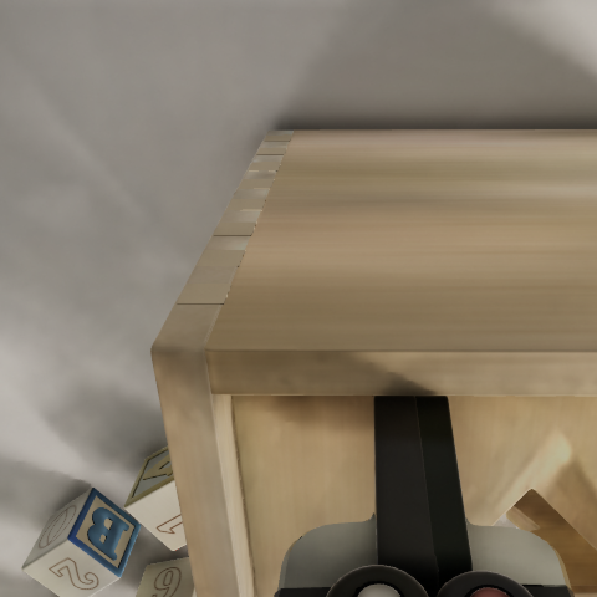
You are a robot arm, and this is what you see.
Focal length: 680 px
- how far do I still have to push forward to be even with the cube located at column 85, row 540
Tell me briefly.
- Roughly 0.116 meters.
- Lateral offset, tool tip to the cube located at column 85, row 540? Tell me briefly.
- Approximately 0.127 meters left.
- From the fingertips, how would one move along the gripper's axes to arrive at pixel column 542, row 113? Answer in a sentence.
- Head 0.052 meters right, 0.027 meters up and 0.138 meters forward.
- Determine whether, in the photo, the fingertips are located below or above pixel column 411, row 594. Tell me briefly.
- The fingertips appear above pixel column 411, row 594 in the photo.
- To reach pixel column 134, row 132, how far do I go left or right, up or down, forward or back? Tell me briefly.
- 0.087 meters left, 0.021 meters up and 0.139 meters forward, gripper frame.
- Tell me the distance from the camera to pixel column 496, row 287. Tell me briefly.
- Approximately 0.126 meters.
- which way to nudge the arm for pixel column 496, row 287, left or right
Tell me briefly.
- Confirmed: right.
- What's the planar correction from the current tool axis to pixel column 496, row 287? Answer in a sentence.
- To center pixel column 496, row 287 on the tool axis, the gripper moves 0.017 meters right and 0.020 meters up.
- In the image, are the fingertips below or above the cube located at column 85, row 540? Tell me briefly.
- In the image, the fingertips are above the cube located at column 85, row 540.
